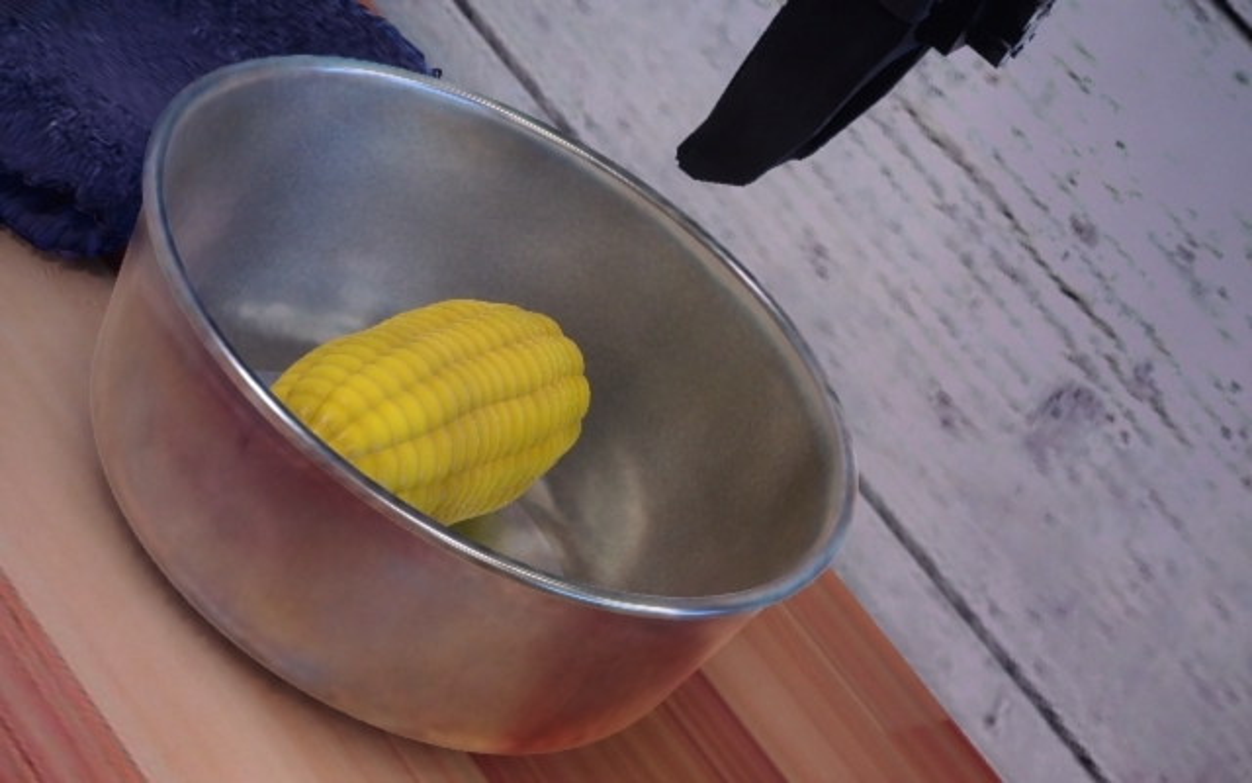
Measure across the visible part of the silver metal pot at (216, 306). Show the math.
Real span ≈ 10.1 cm
Edges: (139, 213), (749, 620)
Apparent span = √((749 - 139)² + (620 - 213)²) = 733 px
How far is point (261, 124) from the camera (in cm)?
62.3
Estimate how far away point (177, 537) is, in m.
0.57
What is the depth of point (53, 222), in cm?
63.3
